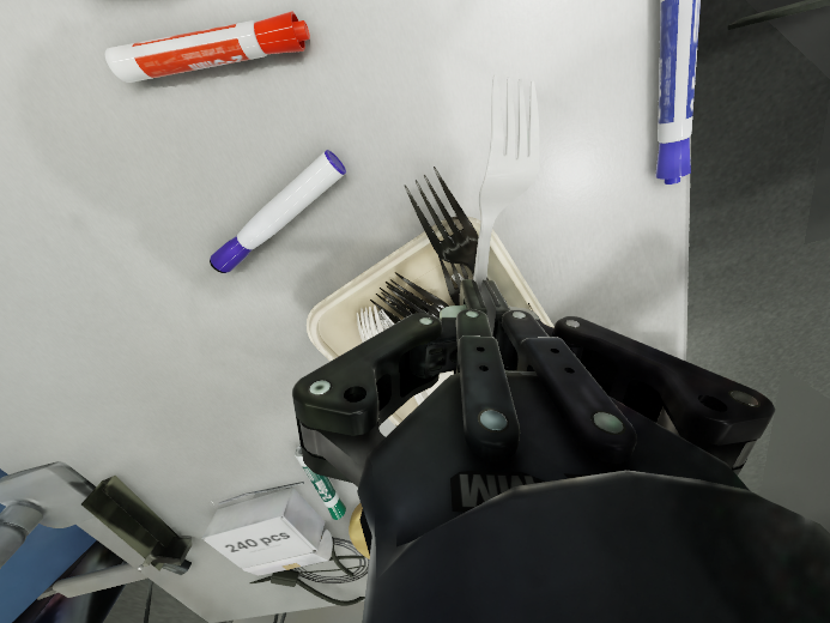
Q1. What is the true length of the red marker at (x=147, y=66), not its size in pixels (cm)?
A1. 9.1 centimetres

Q2. What's the depth of the black fork at (x=458, y=246) in this frame (cm)?
A2. 20.4 centimetres

Q3. What is the depth value of the dark elongated block (cm)?
A3. 41.0 centimetres

Q4. Out of the white box and the red marker at (x=147, y=66), which is closer in?
A4. the red marker

